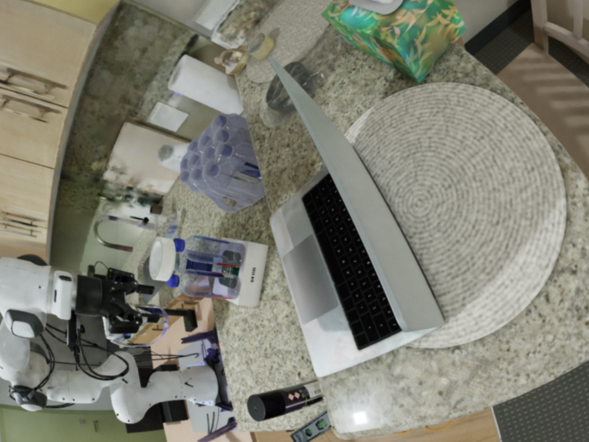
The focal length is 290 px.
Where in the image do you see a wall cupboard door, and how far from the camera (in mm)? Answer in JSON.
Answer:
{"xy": [26, 40], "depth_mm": 411}

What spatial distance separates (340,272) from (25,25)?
3.009 ft

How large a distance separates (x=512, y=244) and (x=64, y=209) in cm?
187.1

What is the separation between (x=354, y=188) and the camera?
0.227 m

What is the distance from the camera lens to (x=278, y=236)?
1.785ft

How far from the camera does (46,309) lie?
0.357 metres

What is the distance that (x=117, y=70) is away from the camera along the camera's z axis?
2.777ft

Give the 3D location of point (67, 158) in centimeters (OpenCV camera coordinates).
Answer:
(-106.1, -29.1, 106.4)

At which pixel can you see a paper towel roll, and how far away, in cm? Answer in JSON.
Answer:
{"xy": [195, 77], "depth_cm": 85.5}

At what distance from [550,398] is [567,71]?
116.0cm

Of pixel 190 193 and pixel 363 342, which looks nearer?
pixel 363 342

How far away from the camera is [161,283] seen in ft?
5.615

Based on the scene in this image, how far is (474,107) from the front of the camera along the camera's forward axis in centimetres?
32.5

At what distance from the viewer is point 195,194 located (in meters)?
1.170

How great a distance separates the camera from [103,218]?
1269 millimetres

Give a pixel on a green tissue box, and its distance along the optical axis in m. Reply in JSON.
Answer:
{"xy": [415, 30], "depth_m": 0.325}

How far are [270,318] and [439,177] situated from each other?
52.6 cm

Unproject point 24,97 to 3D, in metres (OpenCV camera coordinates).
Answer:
(-0.772, -0.353, 0.529)

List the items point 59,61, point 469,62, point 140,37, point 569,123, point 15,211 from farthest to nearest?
point 15,211, point 140,37, point 59,61, point 569,123, point 469,62

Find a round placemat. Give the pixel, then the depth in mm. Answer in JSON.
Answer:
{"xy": [440, 191], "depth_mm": 348}

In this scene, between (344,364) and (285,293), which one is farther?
(285,293)

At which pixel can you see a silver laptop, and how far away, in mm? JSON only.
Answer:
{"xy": [331, 240], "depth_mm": 452}
